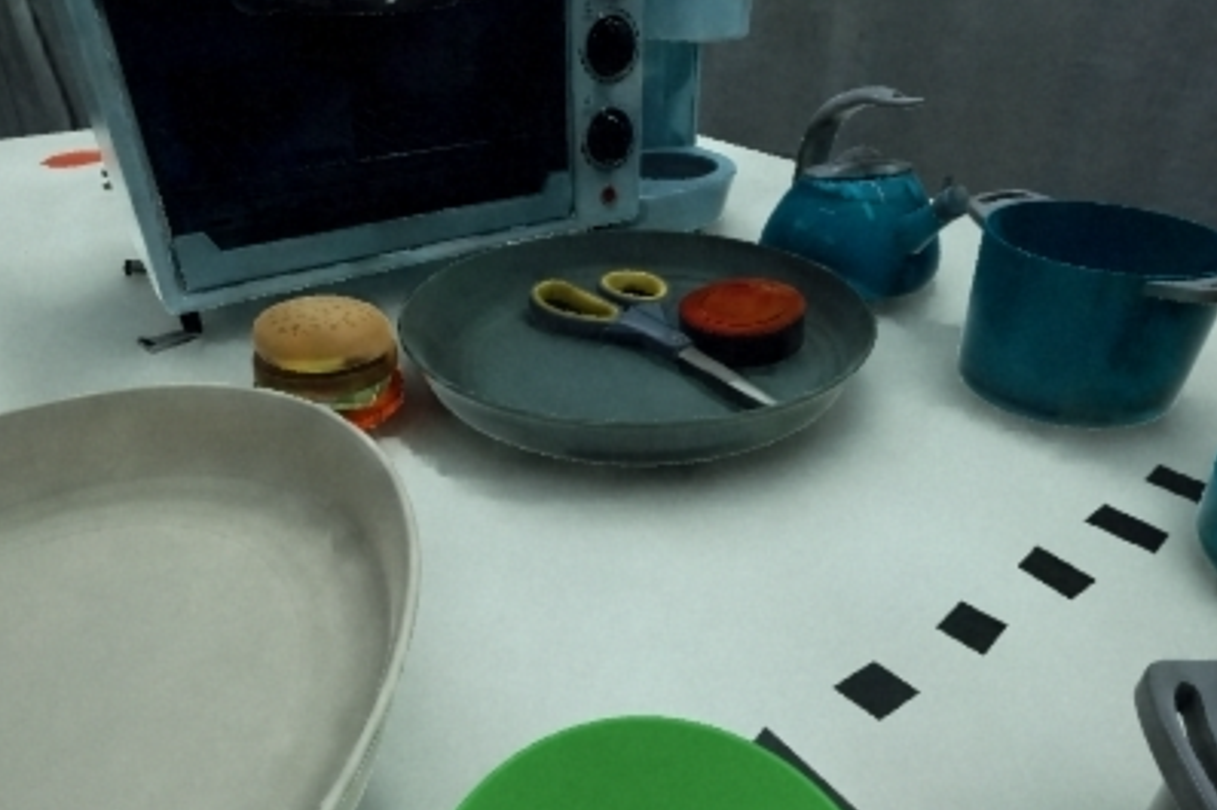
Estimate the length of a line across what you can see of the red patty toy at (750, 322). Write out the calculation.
Real span ≈ 6.7 cm
Edges: (679, 322), (803, 322)
Span in pixels = 803 − 679 = 124 px
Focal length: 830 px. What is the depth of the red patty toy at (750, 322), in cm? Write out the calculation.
Depth = focal length × real span / span in pixels = 830 × 6.7 / 124 = 44.8 cm
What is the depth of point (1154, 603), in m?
0.30
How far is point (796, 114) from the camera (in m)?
1.19
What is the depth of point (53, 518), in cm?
28.5
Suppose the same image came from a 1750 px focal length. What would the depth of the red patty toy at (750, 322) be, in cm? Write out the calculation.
Depth = focal length × real span / span in pixels = 1750 × 6.7 / 124 = 94.6 cm
